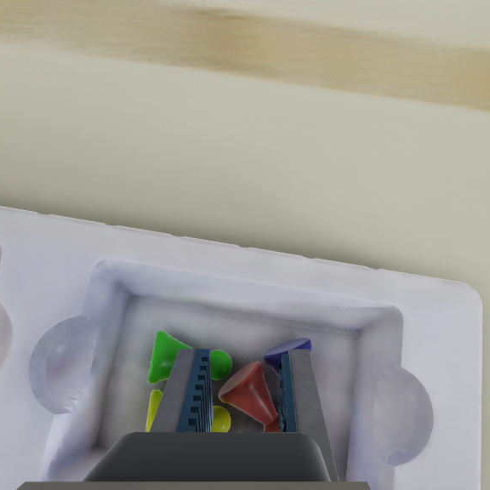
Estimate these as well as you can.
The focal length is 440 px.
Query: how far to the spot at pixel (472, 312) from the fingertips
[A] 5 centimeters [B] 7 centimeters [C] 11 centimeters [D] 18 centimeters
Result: B
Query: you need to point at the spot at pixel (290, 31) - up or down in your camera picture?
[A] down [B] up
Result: B
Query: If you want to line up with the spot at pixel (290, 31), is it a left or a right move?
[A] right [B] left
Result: A
